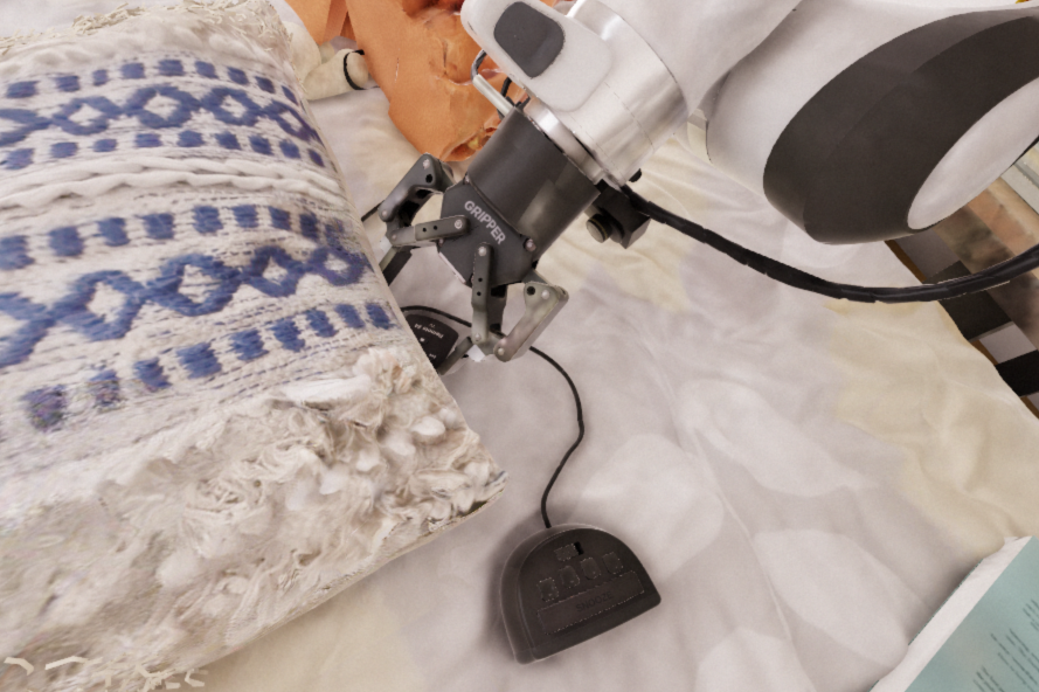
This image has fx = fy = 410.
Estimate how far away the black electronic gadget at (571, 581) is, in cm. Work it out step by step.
Actual size ≈ 9.4 cm
Opposite edges: (502, 616), (632, 551)
Size in the image = √((632 - 502)² + (616 - 551)²) = 145 px
Distance = focal length · actual size / size in the image = 410 · 9.4 / 145 = 26.6 cm
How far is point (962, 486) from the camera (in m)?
0.355
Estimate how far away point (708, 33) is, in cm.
19.4
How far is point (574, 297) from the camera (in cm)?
40.0
